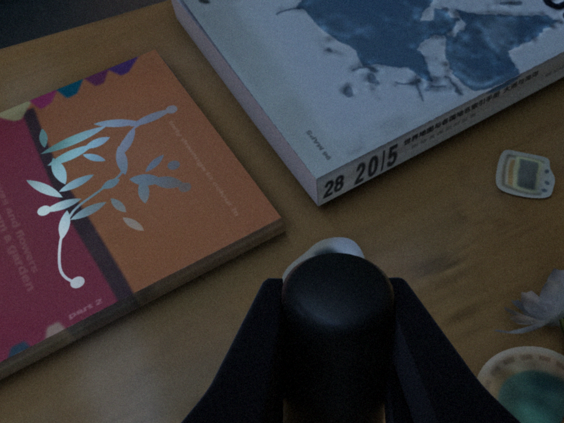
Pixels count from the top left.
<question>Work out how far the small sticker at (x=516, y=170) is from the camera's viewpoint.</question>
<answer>roughly 40.5 cm</answer>
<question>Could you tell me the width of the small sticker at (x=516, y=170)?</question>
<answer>roughly 3.6 cm</answer>
